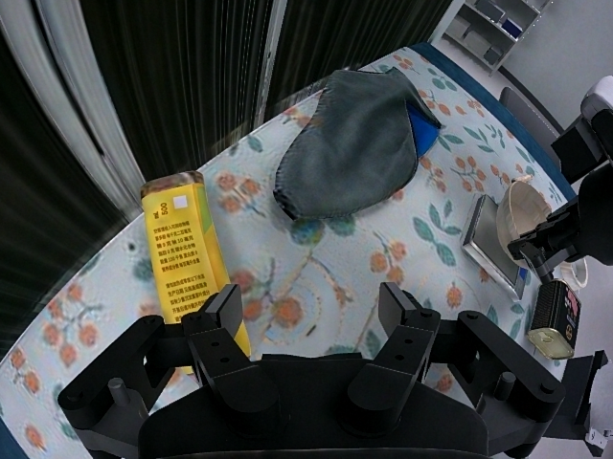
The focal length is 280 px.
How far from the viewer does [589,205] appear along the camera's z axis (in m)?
0.127

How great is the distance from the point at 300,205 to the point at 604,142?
0.832 ft

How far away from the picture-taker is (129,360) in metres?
0.070

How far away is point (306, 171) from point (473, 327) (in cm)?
23.6

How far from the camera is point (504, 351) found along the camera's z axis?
0.069 meters

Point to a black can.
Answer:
(559, 299)

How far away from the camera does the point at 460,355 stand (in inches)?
3.63

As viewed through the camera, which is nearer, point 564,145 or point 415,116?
point 564,145

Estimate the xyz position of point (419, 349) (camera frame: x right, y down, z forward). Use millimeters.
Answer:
(31, 34, 70)

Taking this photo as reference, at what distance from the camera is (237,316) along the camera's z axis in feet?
0.445

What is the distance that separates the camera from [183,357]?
0.315ft

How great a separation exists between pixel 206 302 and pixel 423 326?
96mm

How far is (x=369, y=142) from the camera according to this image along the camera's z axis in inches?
13.42

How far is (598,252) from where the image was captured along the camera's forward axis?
125mm

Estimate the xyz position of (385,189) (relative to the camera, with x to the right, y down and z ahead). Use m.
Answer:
(0.089, -0.045, 0.309)

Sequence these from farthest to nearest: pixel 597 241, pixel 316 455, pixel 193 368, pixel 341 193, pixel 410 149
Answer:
pixel 410 149, pixel 341 193, pixel 597 241, pixel 193 368, pixel 316 455

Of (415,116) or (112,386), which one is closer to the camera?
(112,386)
